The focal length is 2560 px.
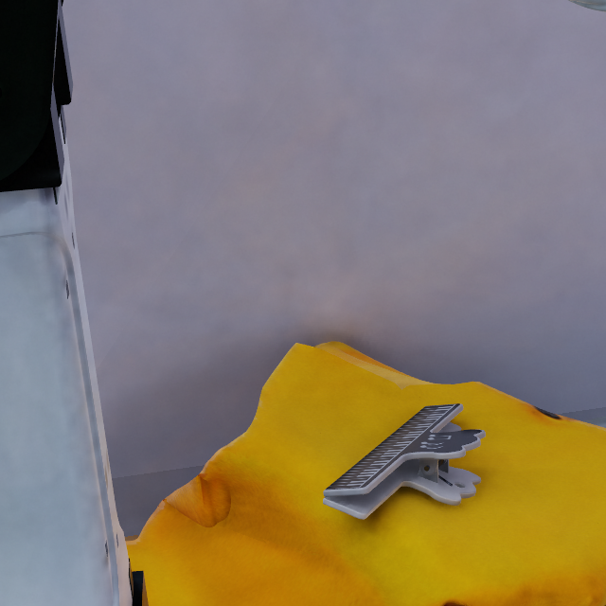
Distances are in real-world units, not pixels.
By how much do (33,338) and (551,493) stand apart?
354mm

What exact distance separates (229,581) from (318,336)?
0.607 ft

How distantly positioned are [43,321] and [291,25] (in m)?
0.388

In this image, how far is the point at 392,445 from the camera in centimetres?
108.2

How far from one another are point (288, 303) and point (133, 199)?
0.329 ft

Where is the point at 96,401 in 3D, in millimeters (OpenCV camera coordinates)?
(-68, 32, 835)

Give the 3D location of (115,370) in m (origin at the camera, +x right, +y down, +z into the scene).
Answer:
(-0.090, 0.032, 1.217)

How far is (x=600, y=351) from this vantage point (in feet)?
4.241

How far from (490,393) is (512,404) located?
0.58 inches

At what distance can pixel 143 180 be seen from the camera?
3.839 feet

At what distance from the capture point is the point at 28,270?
781mm

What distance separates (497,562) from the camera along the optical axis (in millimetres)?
1012

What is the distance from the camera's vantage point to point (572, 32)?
1195 mm

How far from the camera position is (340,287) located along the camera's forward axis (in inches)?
48.40

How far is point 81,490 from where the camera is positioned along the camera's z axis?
82.9 centimetres

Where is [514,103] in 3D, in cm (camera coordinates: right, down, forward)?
(9.9, -9.3, 120.6)

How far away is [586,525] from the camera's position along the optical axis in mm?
1056
